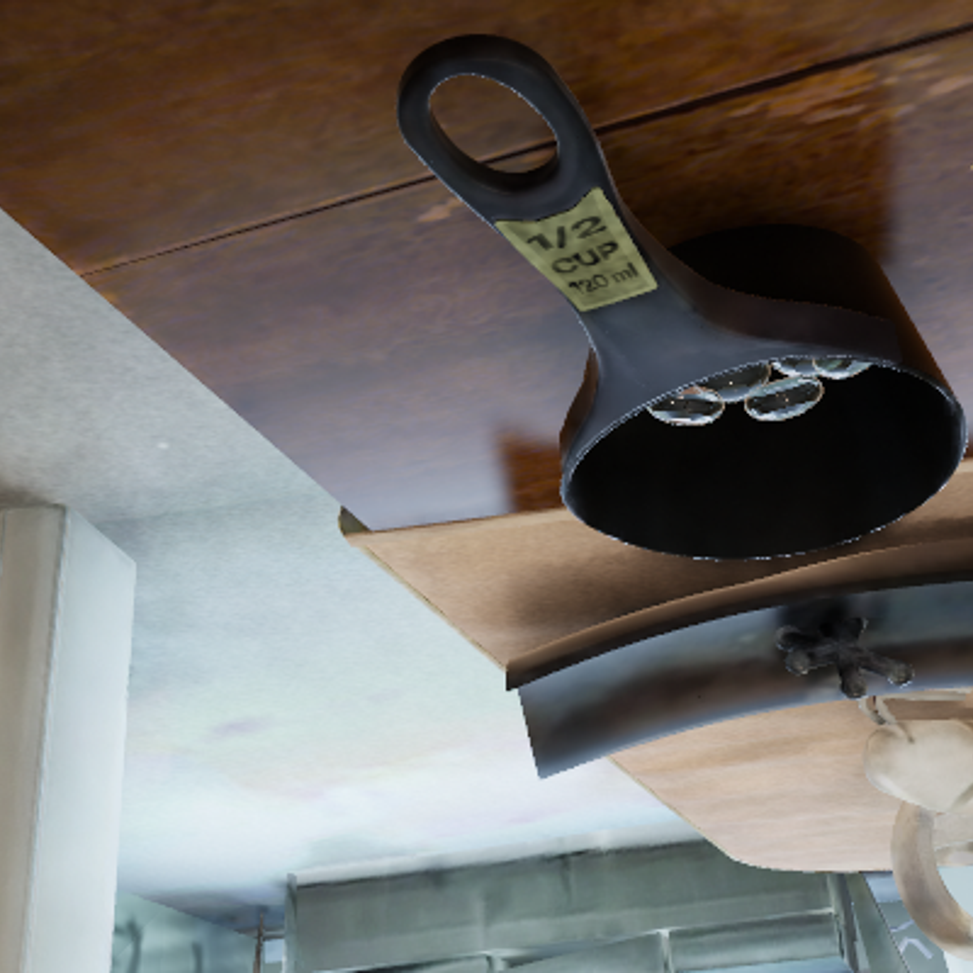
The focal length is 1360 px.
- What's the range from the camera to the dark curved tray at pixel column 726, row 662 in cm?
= 44.4
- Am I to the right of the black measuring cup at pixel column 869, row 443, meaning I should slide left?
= nope
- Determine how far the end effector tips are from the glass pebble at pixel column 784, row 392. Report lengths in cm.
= 19.0
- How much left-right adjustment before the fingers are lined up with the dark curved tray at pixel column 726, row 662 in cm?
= right by 6.5
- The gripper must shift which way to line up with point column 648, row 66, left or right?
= right
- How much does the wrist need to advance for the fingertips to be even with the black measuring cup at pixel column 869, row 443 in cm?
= 16.5
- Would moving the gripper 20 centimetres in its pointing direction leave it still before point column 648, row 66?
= nope
